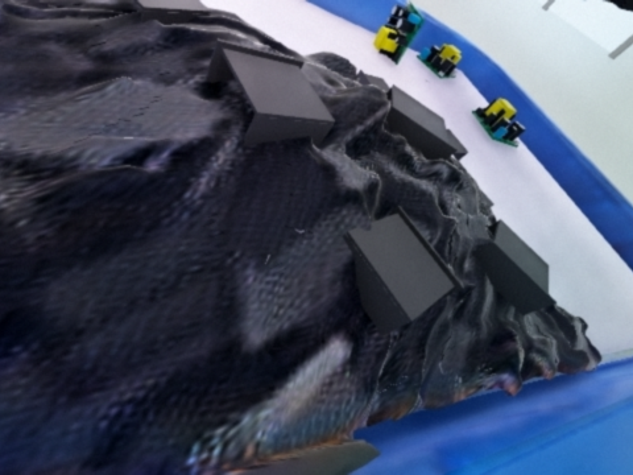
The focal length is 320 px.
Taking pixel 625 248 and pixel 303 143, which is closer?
pixel 303 143

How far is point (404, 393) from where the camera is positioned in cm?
7.7

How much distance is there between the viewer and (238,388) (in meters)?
0.053

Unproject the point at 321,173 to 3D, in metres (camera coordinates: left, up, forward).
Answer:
(-0.001, 0.014, 0.070)

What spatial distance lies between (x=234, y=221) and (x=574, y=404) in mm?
101

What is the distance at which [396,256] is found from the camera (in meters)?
0.070

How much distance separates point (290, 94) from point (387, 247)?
3.9 cm

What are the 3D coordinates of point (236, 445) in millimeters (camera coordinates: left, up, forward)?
(13, -33, 49)

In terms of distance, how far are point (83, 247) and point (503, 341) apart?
10.8 centimetres

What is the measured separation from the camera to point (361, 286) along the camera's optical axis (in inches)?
2.64

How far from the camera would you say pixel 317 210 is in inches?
2.65

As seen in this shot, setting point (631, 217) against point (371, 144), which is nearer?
point (371, 144)

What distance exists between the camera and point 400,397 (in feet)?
0.250

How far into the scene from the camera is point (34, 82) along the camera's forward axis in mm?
63

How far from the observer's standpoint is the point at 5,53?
0.064 m

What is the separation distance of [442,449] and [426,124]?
8.2 cm

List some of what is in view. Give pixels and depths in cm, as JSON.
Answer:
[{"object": "dark grey cover", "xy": [404, 283], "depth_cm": 6.6}]

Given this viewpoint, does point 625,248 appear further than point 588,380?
Yes
